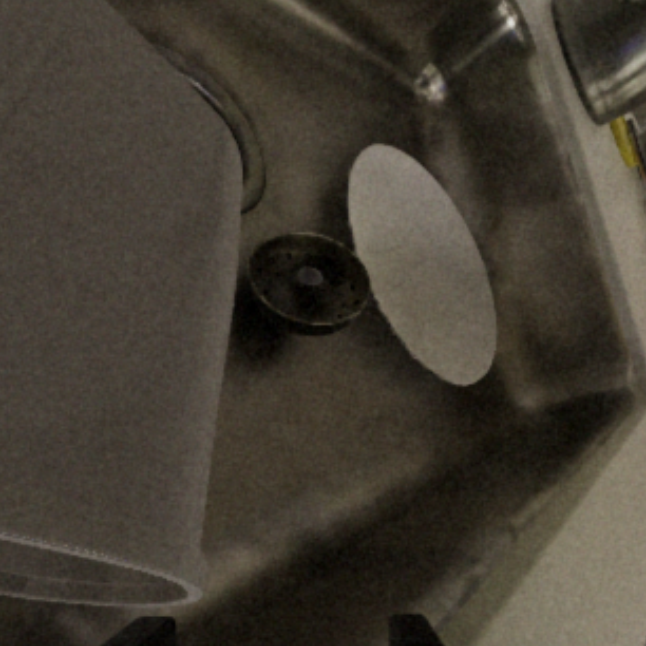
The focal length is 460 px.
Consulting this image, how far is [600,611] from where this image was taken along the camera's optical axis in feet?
0.625

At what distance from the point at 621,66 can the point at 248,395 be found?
547 millimetres

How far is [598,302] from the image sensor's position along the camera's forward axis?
496 mm

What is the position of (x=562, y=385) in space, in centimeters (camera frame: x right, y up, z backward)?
(27.3, -8.5, -50.9)

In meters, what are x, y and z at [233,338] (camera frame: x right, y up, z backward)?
(-0.053, -0.019, -0.286)

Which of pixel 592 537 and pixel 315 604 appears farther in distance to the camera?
pixel 592 537

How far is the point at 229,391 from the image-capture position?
266mm

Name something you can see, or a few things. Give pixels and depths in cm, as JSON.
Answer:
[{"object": "white plate", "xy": [412, 248], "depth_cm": 48.5}, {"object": "sink stopper", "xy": [311, 307], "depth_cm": 31.8}]

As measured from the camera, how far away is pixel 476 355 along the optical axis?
0.467m

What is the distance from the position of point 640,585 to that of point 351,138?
43.0cm

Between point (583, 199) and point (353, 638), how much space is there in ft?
1.686

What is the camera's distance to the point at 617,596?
21.1 centimetres

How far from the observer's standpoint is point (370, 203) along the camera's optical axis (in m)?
0.444

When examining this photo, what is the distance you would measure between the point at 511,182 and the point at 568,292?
0.139 metres

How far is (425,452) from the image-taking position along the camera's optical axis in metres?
0.365

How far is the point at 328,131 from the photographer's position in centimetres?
45.7
